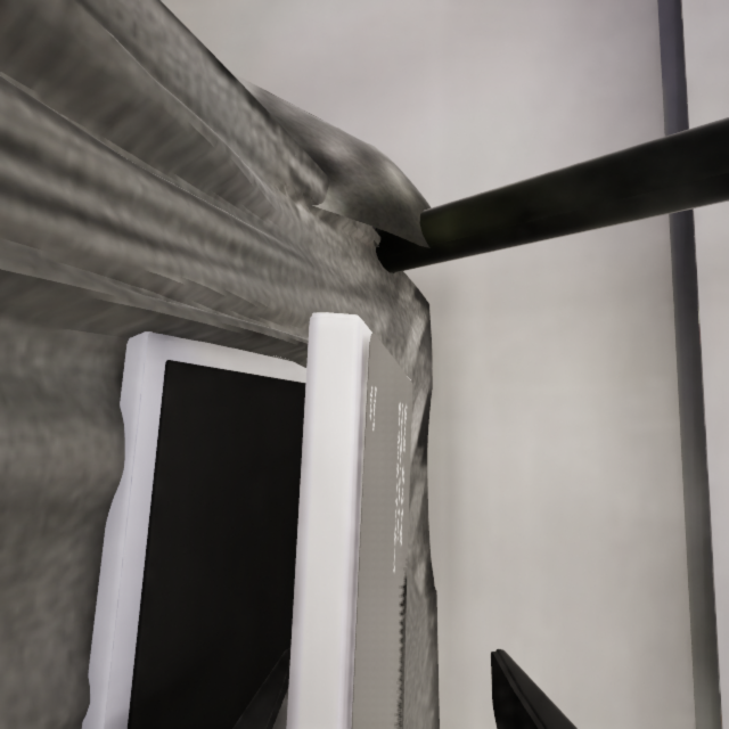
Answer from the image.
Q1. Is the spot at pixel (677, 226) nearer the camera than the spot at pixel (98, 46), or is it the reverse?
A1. the spot at pixel (98, 46)

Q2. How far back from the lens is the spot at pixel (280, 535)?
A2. approximately 12.7 cm

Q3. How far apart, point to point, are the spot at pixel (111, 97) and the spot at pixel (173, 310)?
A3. approximately 4.8 cm

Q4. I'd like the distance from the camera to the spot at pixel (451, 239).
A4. approximately 19.1 cm

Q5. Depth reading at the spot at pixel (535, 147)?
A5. approximately 24.0 cm

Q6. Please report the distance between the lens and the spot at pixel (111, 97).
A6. approximately 9.1 cm

